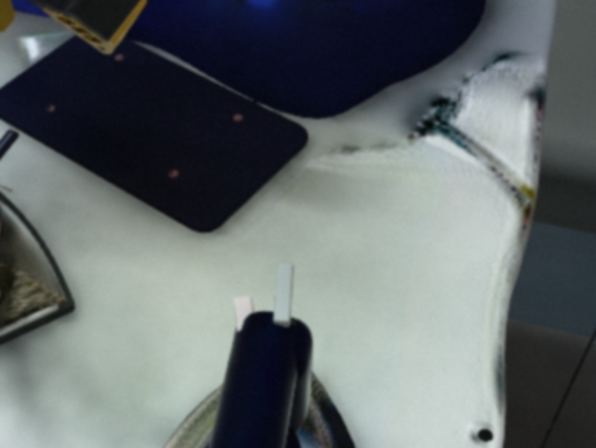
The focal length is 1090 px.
Input: the spot at <316, 39> vs the spot at <155, 437>, which is further away
Output: spot at <316, 39>
Input: Which is nearest the camera out of the spot at <76, 439> and the spot at <373, 58>?
Output: spot at <76, 439>
Input: camera distance: the spot at <304, 93> less than the spot at <152, 344>? Write 1 for yes and 0 for no.
Output: 0
Input: Tell me the distance from the viewpoint to the spot at <322, 346>. In centimetres, please. Leave out the unit.
Output: 63.2
Input: Give me the direct distance from the spot at <304, 93> to the spot at <316, 39>. In centimetres, please. Leave out the unit.
Output: 4.4
